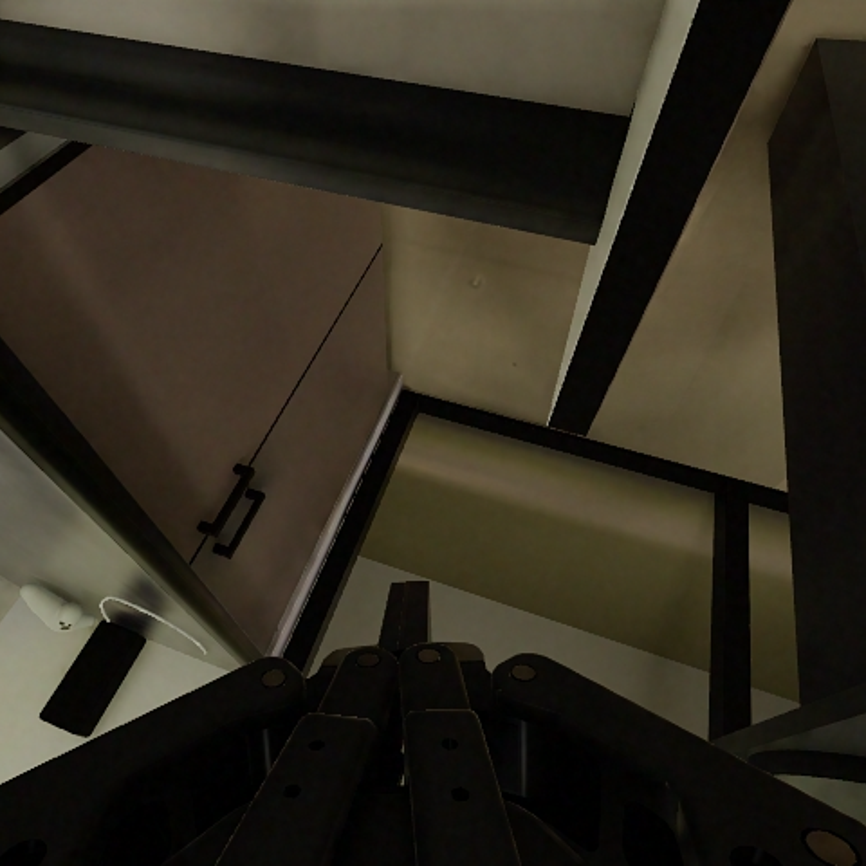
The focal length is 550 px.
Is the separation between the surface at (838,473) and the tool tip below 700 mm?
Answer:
Yes.
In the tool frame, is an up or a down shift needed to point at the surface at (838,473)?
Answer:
Down.
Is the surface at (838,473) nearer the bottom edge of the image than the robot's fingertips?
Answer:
No.
